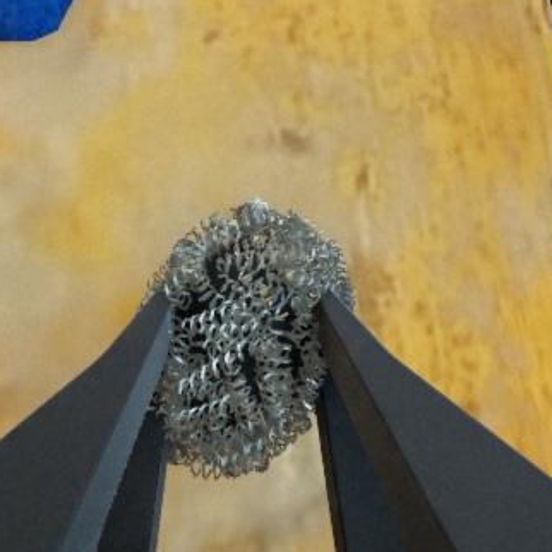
Between the spot at x=362, y=491 and the spot at x=26, y=429, which is nearer the lens?
The spot at x=26, y=429.

is the spot at x=336, y=299 nearer to camera compared to the spot at x=60, y=453
No.

Say the depth of the spot at x=21, y=448. I need it in centimetres.
6.1 centimetres.

Can you tell how far the spot at x=427, y=434 is from the camera (centimetres)?
6.7 centimetres.

Give me the depth of the spot at x=105, y=379. I need it in centimetres.
7.5 centimetres.

How far is it from the spot at x=21, y=448 over to the spot at x=60, y=453 (centimetres)?
0.5 centimetres.

Measure the straight-line distance from the spot at x=105, y=379 to the spot at x=362, y=491. I need it in centimetres.
5.3 centimetres.

